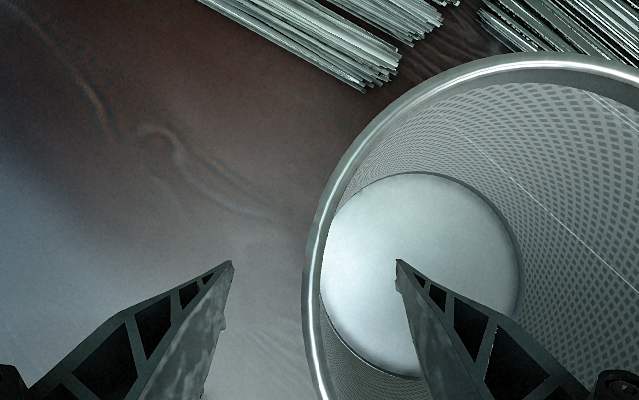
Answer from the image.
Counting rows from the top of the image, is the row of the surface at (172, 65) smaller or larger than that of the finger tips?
Smaller
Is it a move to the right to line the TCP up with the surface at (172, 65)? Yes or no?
No
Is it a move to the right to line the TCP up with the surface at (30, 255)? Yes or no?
No
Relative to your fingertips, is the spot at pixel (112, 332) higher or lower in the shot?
Lower
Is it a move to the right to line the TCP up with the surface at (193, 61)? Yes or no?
No
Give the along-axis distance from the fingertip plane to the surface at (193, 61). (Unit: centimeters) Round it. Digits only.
21
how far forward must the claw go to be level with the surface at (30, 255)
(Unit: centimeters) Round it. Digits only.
14
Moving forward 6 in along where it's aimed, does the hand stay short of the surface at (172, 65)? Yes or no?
Yes
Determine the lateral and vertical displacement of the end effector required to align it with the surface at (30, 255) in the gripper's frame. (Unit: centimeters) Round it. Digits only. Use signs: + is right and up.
-21, -7
